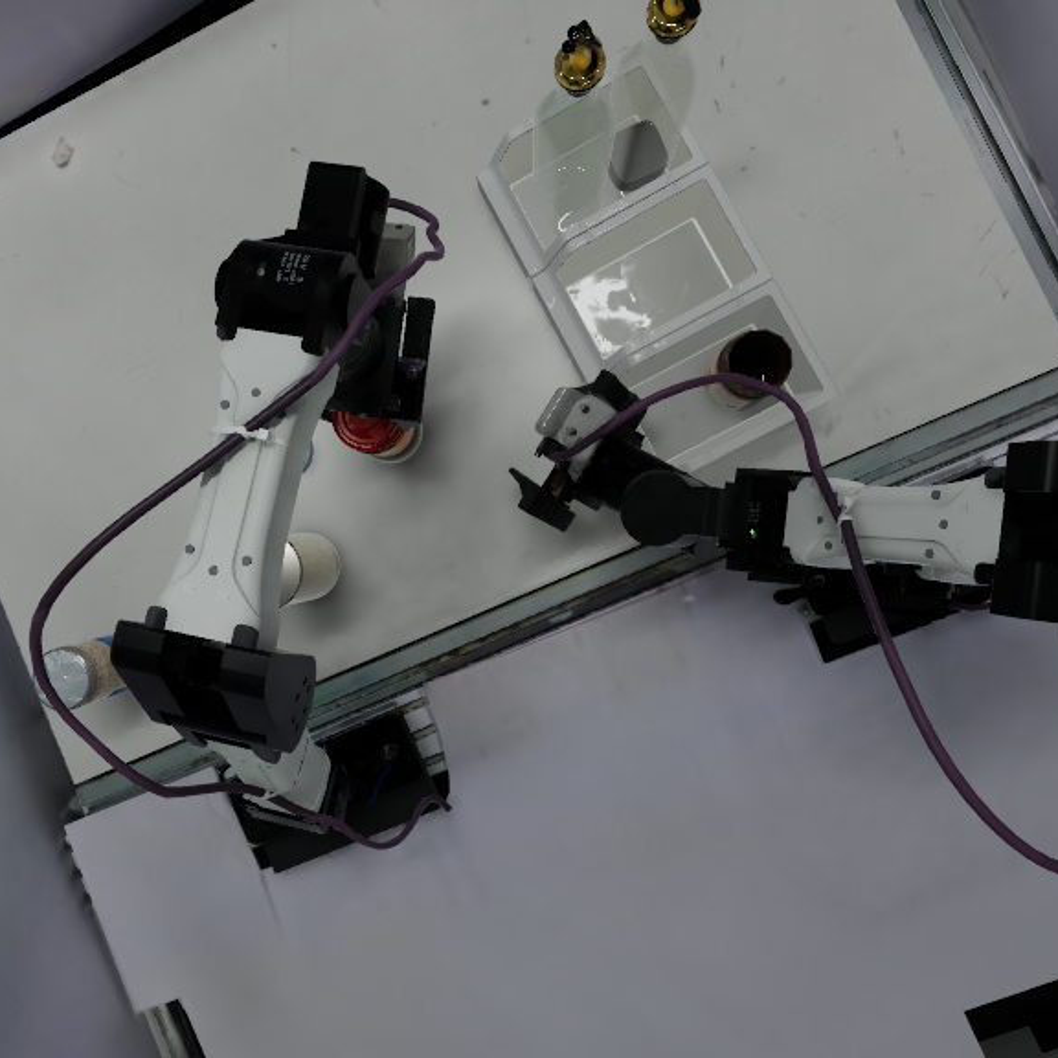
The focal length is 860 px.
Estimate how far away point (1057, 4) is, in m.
0.75
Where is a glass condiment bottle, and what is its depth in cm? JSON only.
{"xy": [585, 118], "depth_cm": 66.3}
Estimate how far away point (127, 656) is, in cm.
47.1
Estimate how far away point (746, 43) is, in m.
0.85
